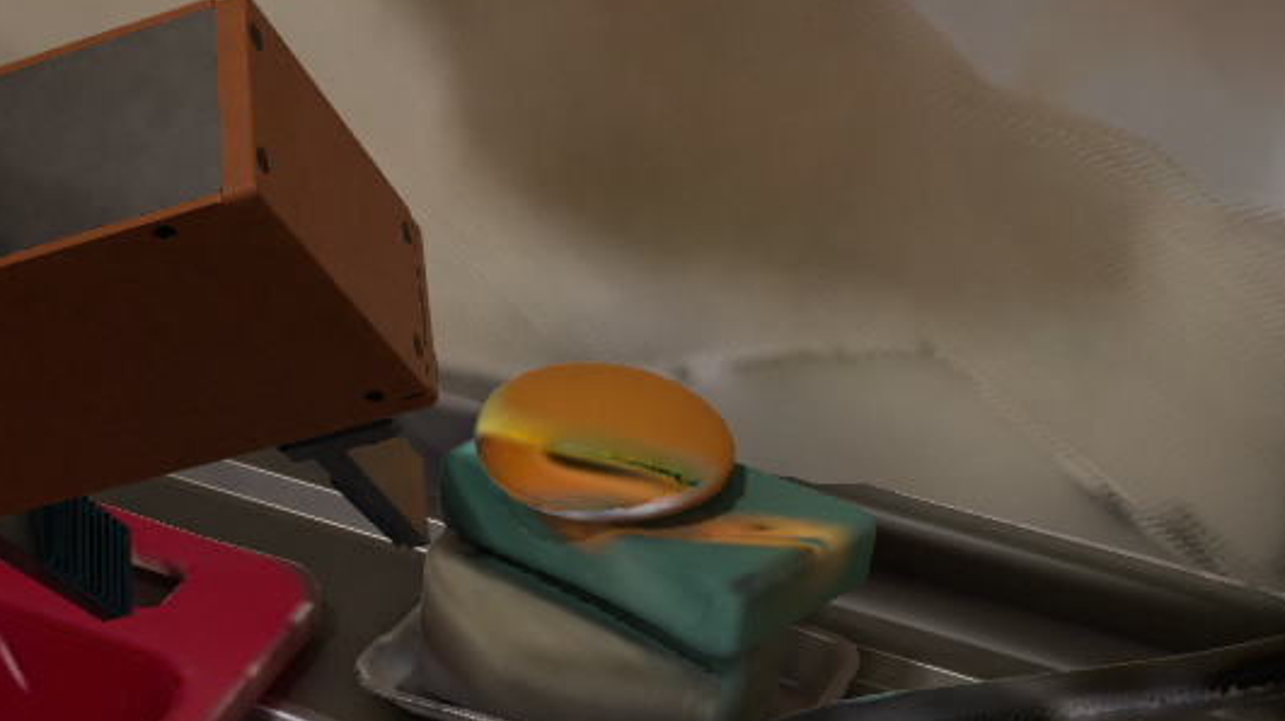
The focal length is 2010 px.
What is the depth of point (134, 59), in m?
0.36
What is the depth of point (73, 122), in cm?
35.5
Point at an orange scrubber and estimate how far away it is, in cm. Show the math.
Position in the image: (676, 446)
Edges: (474, 442), (733, 442)
Apparent span = 733 − 474 = 259 px
Real span ≈ 7.7 cm
Depth = focal length × real span ÷ apparent span = 2010 × 7.7 ÷ 259 = 59.8 cm
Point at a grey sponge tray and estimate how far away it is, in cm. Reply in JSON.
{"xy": [400, 642], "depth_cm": 65.9}
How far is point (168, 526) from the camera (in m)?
0.70
